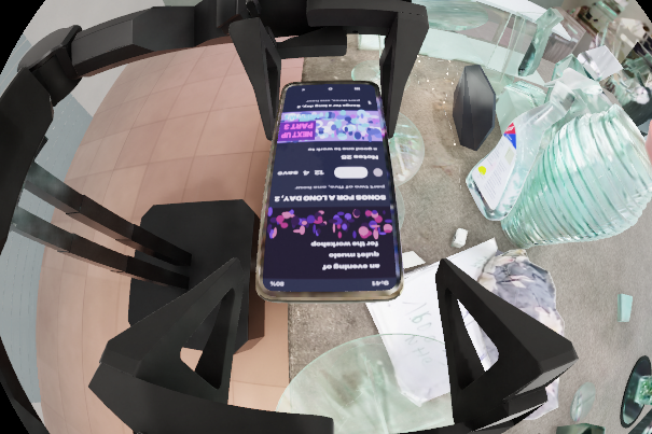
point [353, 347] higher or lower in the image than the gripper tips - Lower.
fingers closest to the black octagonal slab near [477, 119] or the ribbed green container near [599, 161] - The ribbed green container.
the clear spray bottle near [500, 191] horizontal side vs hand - Right.
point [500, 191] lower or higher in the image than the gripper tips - Higher.
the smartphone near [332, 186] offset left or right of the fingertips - 0.4 cm left.
